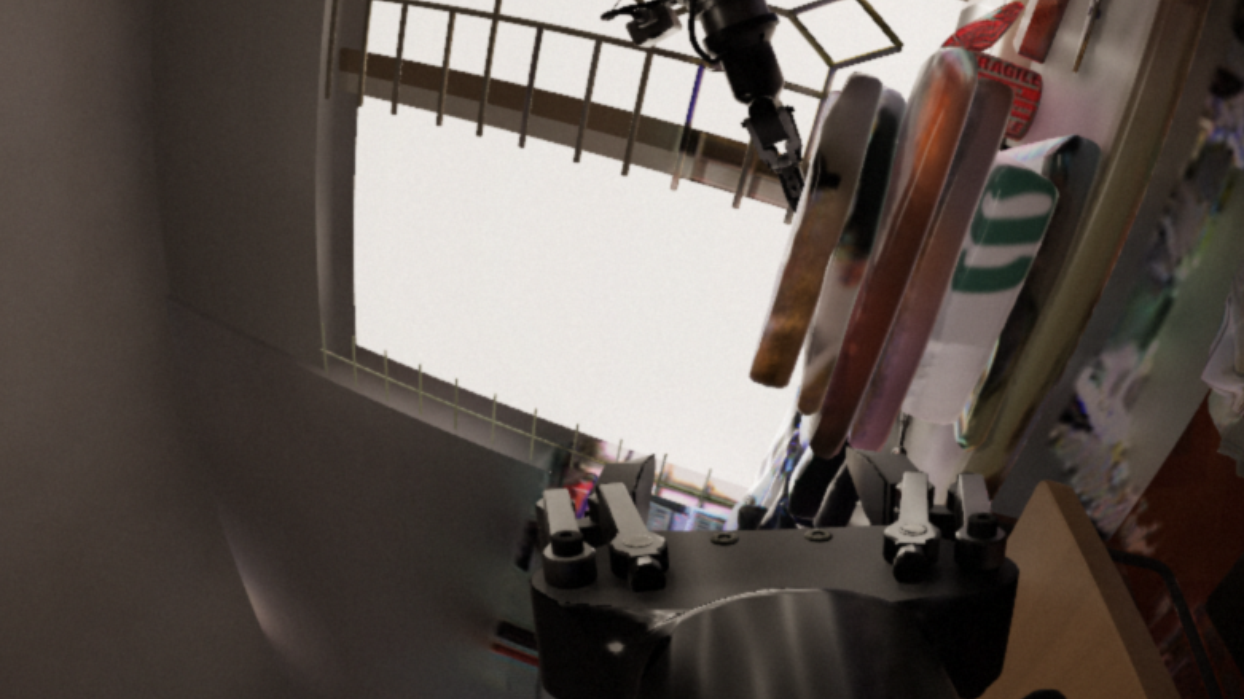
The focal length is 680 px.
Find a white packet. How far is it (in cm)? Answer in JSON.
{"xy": [886, 126], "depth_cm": 42.7}
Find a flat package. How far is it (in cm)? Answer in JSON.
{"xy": [883, 293], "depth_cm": 42.4}
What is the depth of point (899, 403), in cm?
44.7
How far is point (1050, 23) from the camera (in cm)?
52.9
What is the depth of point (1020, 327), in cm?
43.0
